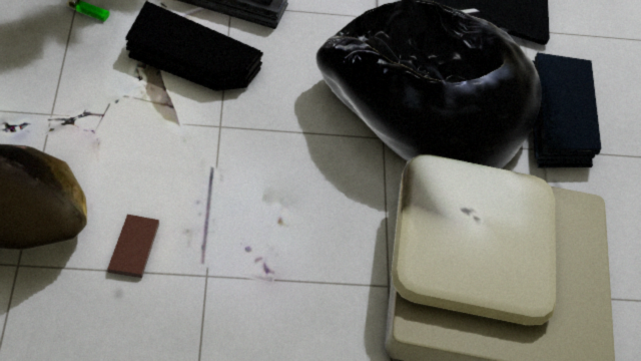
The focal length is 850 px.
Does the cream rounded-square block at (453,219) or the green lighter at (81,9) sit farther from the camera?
green lighter

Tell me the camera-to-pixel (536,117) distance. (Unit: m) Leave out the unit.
1.55

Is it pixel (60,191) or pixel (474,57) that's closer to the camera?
pixel (60,191)

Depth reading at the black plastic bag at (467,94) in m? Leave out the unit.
1.43

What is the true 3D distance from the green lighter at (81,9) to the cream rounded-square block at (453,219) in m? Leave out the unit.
0.84

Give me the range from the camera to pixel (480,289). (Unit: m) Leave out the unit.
1.31

